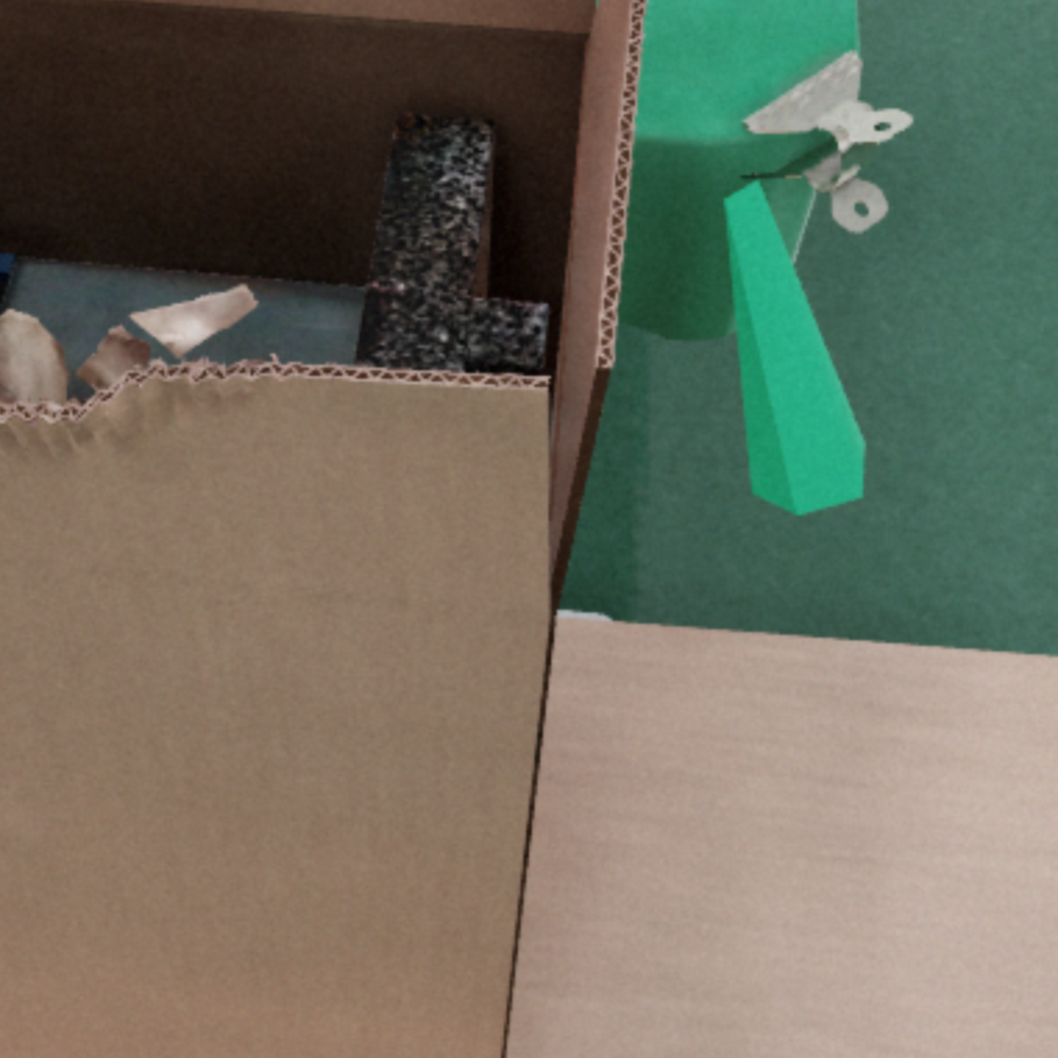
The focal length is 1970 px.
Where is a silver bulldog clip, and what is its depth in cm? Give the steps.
Location: (811, 107)
Edges: (782, 96), (885, 214)
Apparent size = √((885 − 782)² + (214 − 96)²) = 157 px
Real size ≈ 7.7 cm
Distance from the camera = focal length × real size / apparent size = 1970 × 7.7 / 157 = 96.6 cm
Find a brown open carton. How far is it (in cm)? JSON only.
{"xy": [268, 633], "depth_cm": 71.5}
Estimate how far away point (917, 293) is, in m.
1.81
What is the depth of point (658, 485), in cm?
168.8
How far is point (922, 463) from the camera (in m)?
1.69
